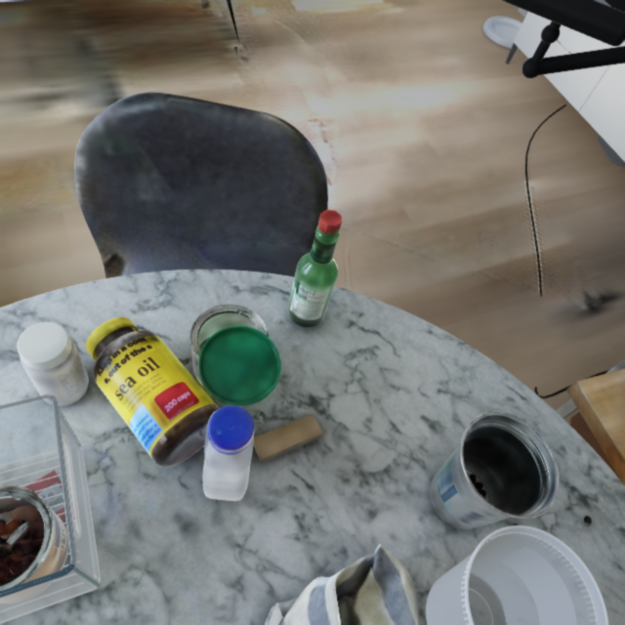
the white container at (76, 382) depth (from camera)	55.6 centimeters.
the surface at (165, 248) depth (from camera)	98.5 centimeters.
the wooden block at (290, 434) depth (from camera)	58.5 centimeters.
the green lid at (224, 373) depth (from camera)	55.4 centimeters.
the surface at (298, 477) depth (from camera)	57.5 centimeters.
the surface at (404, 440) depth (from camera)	61.8 centimeters.
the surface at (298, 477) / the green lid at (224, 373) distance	14.0 centimeters.
